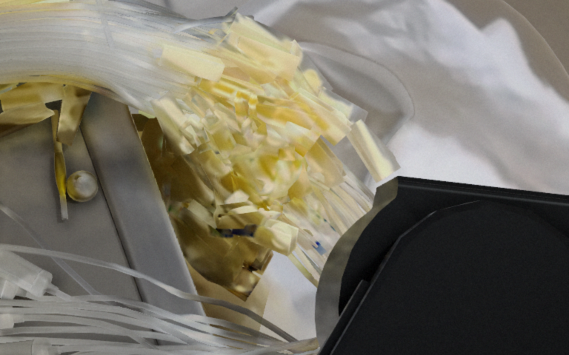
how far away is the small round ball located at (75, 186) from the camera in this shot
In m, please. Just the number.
1.24
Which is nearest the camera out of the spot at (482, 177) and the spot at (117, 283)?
spot at (117, 283)
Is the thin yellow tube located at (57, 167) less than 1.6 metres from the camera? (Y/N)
Y
